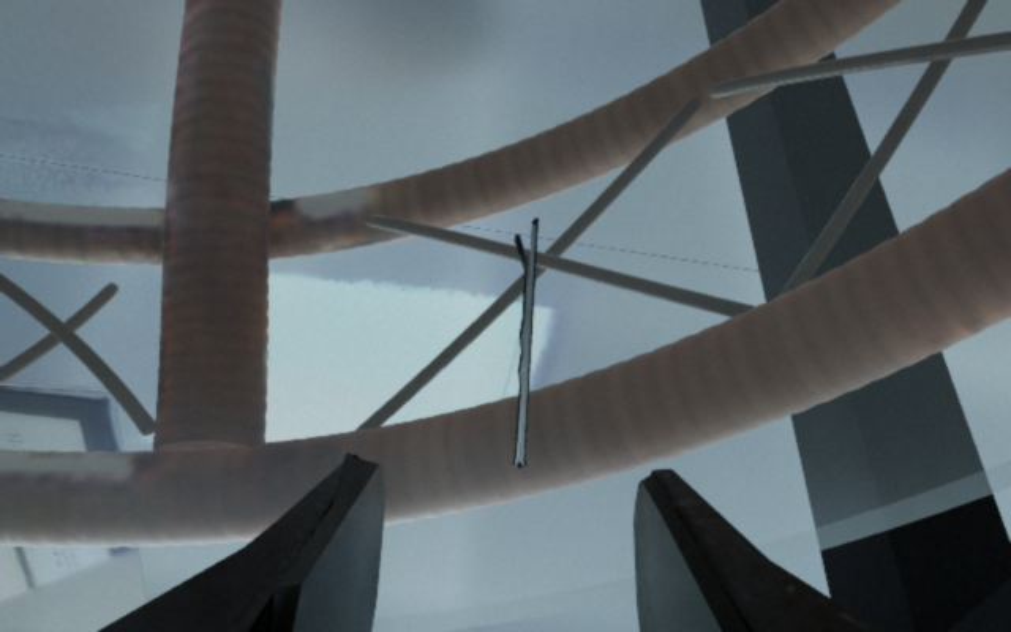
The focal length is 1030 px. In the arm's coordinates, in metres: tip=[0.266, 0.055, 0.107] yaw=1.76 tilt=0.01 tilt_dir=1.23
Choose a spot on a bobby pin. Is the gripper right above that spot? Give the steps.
Bobby pin: at (523, 340)
Spot straight below the gripper: (507, 345)
Offset right in the picture ≈ 0.002 m
Offset up in the picture ≈ 0.004 m
Picture right, in the arm's axes = (cos(yaw), sin(yaw)) = (cos(1.76), sin(1.76)) = (-0.188, 0.982)
Picture up, in the arm's axes = (-sin(yaw), cos(yaw)) = (-0.982, -0.188)
Move = offset right × picture right + offset up × picture up = 0.002 × (-0.188, 0.982) + 0.004 × (-0.982, -0.188) = (-0.004, 0.001) m
New position = tip + move = (0.266, 0.055) + (-0.004, 0.001) = (0.262, 0.056) m
Distance to move = √((-0.004)² + 0.001²) = 0.004 m
Lined up (within 0.02 m)? 0.004 < 0.02, so yes
